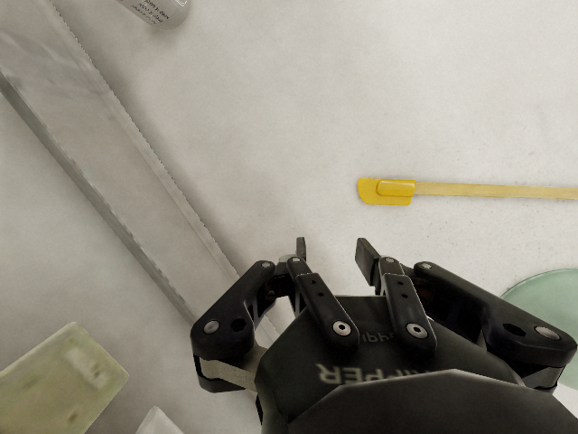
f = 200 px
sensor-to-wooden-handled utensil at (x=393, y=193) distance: 26.0 centimeters.
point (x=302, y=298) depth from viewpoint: 9.9 centimeters.
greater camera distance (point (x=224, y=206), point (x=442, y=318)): Point (x=224, y=206).
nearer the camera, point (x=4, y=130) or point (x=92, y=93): Point (x=4, y=130).
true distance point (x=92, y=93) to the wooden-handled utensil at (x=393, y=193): 41.6 centimeters.
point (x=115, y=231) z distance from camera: 23.1 centimeters.
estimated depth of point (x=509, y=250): 27.0 centimeters.
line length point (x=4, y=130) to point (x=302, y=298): 31.0 centimeters.
